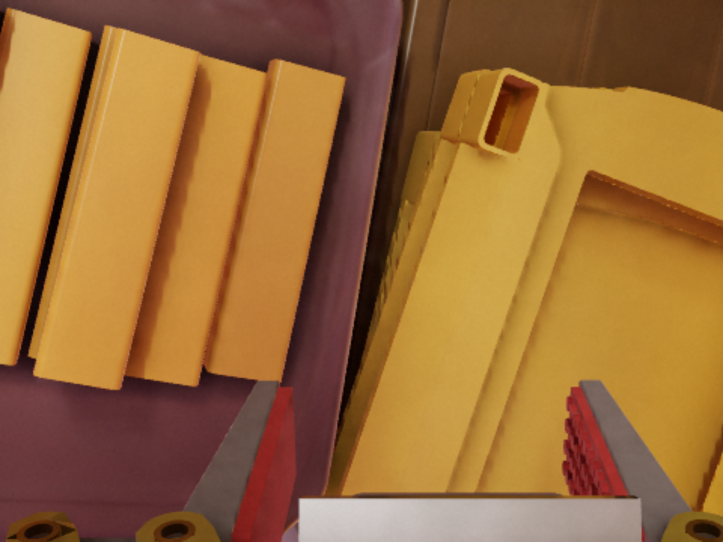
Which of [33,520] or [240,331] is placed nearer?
[33,520]

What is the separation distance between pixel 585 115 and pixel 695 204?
75 mm

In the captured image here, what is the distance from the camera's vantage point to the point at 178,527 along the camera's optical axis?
13.7 cm

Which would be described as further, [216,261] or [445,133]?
[445,133]

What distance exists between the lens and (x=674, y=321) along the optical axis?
527 mm

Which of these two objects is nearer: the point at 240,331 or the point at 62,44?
the point at 62,44

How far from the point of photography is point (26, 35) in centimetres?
36.1

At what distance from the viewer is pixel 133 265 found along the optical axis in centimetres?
36.4

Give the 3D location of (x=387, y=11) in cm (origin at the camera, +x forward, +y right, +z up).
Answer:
(41.7, 1.2, 11.8)

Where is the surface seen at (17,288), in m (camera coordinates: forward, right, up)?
(0.373, -0.137, -0.007)

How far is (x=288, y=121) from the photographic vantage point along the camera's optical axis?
39.3cm

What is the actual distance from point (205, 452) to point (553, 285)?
20.7 centimetres

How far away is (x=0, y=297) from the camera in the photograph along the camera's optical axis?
1.219 ft

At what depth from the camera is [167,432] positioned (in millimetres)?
419

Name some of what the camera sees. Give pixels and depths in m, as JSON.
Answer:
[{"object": "loose yellow post", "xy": [146, 164], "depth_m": 0.360}]

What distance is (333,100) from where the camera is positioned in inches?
15.62

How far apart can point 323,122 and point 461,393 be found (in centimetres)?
13.8

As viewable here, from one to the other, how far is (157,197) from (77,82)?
57 mm
